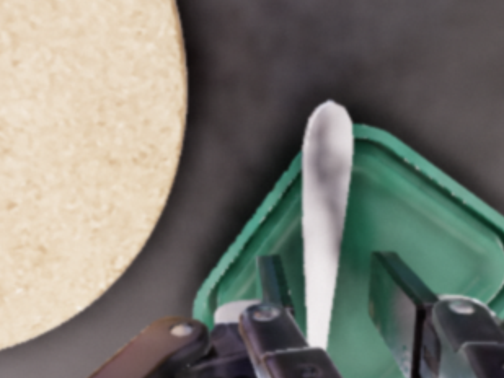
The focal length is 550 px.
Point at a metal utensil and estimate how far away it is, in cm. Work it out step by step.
Position in the image: (318, 145)
Opposite edges: (303, 225), (343, 225)
Size in the image = 343 − 303 = 40 px
Physical size ≈ 1.1 cm
Distance = focal length × physical size / size in the image = 550 × 1.1 / 40 = 15.1 cm
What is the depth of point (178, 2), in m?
0.15
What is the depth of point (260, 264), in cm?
15.6
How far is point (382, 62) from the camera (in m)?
0.15
